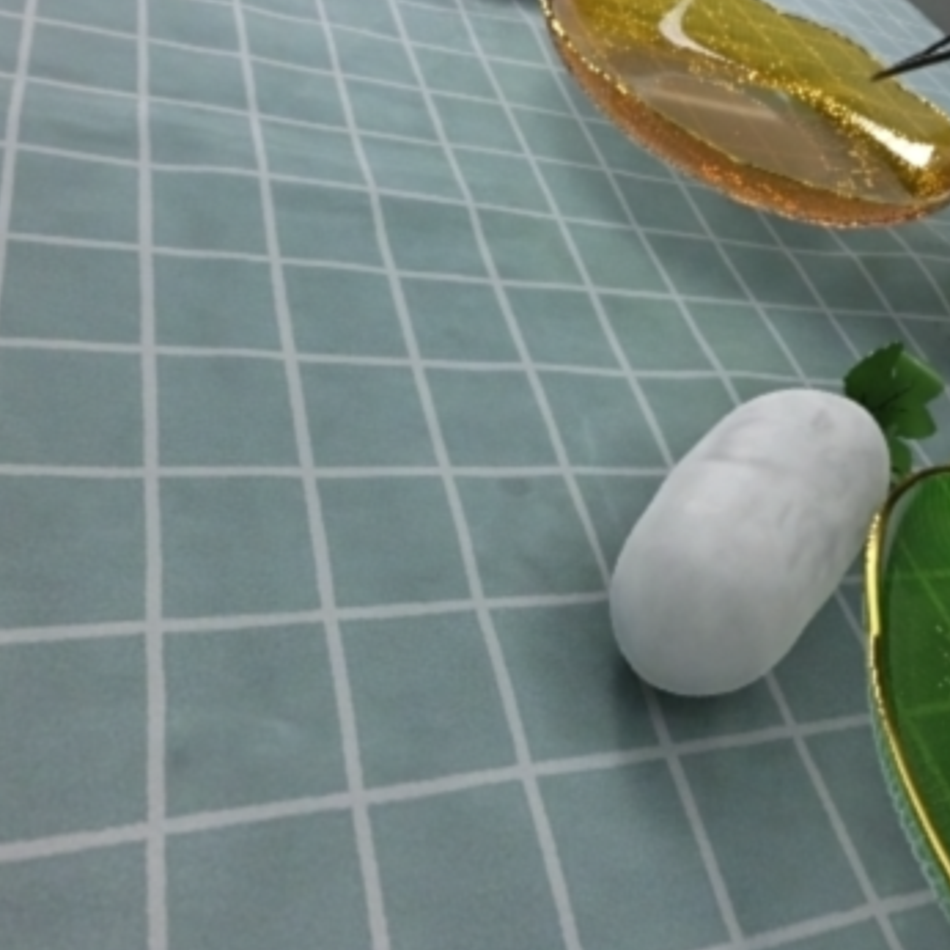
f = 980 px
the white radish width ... 5.5 cm
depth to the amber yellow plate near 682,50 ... 59.4 cm
